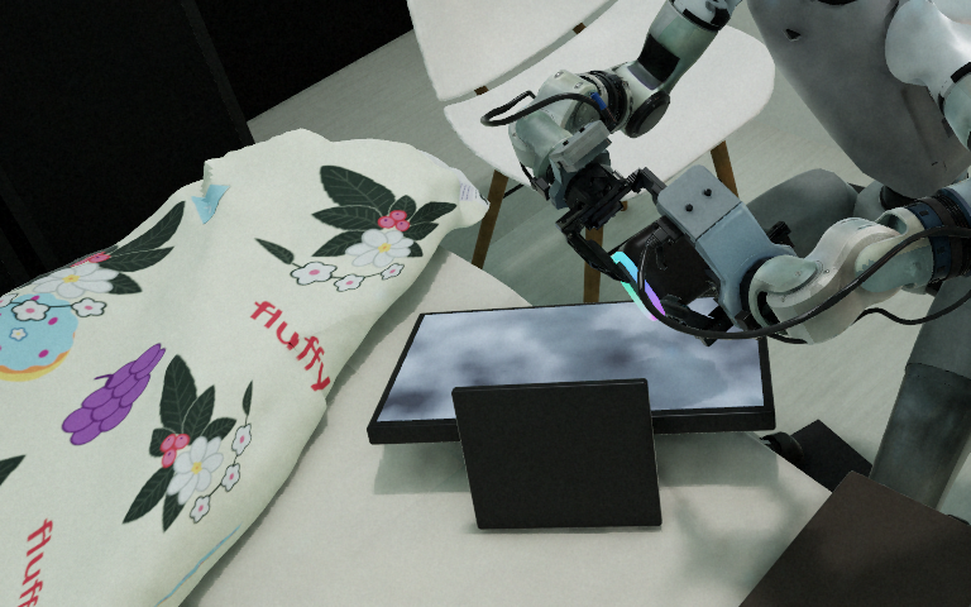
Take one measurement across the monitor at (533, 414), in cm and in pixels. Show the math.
Physical size ≈ 39.6 cm
Opposite edges: (371, 418), (775, 410)
Size in pixels = √((775 − 371)² + (418 − 410)²) = 404 px
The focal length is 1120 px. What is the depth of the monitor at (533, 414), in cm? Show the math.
Depth = focal length × physical size ÷ size in pixels = 1120 × 39.6 ÷ 404 = 109.8 cm
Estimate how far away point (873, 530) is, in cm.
99.3
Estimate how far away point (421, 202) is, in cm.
140.7
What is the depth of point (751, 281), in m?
0.84
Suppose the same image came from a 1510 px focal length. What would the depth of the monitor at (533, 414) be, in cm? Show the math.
Depth = focal length × physical size ÷ size in pixels = 1510 × 39.6 ÷ 404 = 148.0 cm
